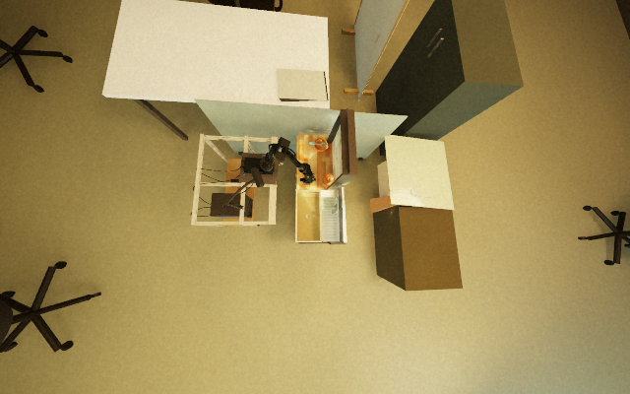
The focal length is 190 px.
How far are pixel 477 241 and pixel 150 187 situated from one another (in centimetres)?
316.7

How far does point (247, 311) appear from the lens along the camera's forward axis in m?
1.554

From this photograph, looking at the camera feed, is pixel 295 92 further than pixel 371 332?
No

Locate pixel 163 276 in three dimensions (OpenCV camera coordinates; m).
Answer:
(-1.249, 0.655, 1.533)

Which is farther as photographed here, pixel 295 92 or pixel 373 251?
pixel 373 251

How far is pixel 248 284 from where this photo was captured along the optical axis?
1.591 metres

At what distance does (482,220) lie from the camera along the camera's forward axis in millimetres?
1930

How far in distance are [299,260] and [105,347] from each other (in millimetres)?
1584

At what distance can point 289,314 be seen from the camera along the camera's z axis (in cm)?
158.4

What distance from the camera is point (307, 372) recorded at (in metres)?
1.524

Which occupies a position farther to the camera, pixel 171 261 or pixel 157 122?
pixel 157 122

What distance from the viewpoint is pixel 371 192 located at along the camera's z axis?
1852mm

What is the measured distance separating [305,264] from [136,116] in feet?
6.850

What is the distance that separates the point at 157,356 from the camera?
1.436 metres

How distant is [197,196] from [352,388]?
1938mm

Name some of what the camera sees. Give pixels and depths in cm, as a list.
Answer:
- laptop (302, 86): 116.4 cm

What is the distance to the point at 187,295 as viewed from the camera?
152.7cm

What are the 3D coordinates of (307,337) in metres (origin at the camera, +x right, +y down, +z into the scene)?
(-0.062, 1.187, 1.569)
